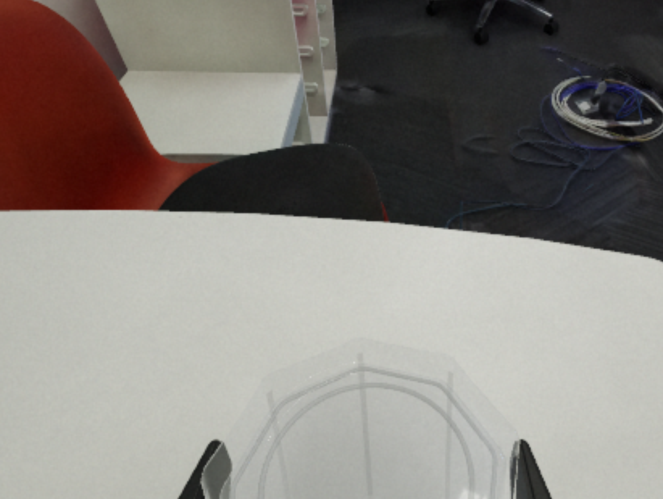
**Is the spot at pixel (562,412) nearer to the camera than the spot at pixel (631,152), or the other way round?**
Should be the spot at pixel (562,412).

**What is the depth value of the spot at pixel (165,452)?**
I'd estimate 26.5cm.

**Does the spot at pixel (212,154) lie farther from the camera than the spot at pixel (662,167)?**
no

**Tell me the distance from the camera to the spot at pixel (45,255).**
The depth is 36.5cm.

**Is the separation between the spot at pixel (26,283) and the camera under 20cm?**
no

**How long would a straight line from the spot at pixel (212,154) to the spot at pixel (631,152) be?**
Just about 137.2cm.

